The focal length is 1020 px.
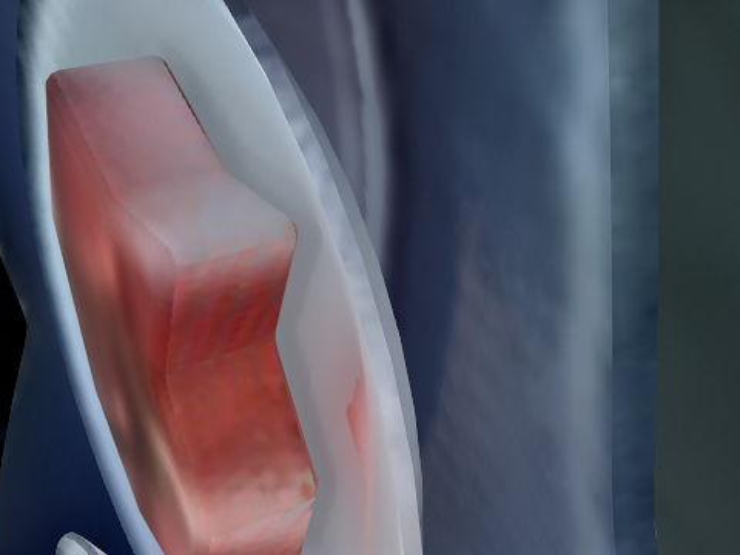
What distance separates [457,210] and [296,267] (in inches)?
1.11

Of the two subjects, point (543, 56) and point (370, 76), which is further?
point (370, 76)

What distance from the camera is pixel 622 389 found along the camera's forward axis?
0.14 m

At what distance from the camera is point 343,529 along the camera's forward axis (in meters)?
0.17

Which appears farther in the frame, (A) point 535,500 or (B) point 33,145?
(B) point 33,145

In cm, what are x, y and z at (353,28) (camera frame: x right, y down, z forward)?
(-0.3, -3.9, 16.0)

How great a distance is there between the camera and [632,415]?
0.453 feet

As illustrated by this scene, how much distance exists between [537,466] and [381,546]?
26mm

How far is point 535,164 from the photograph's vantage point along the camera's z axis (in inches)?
5.38

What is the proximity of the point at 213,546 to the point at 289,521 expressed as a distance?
0.01m

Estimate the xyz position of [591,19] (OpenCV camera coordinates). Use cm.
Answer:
(2.7, -3.1, 12.4)

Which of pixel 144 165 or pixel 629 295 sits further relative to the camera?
pixel 144 165

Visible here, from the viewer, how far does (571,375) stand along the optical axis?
142mm

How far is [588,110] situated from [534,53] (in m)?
0.01

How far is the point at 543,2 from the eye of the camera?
12.8cm

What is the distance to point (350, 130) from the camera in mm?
170

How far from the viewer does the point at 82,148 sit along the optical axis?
0.16 metres

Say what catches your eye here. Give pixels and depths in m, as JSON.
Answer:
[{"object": "red chunk", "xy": [205, 353], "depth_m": 0.158}]
